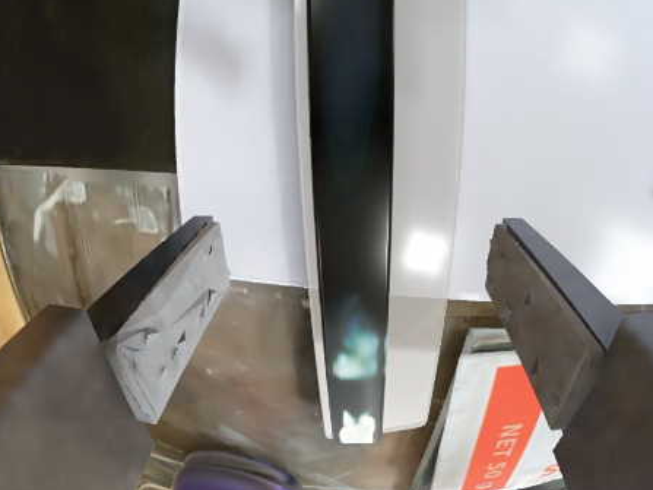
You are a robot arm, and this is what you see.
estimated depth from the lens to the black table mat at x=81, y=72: 121 millimeters
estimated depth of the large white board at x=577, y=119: 110 millimeters
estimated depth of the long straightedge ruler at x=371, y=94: 103 millimeters
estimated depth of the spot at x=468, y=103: 113 millimeters
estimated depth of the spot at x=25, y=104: 128 millimeters
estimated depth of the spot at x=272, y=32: 109 millimeters
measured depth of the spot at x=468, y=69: 108 millimeters
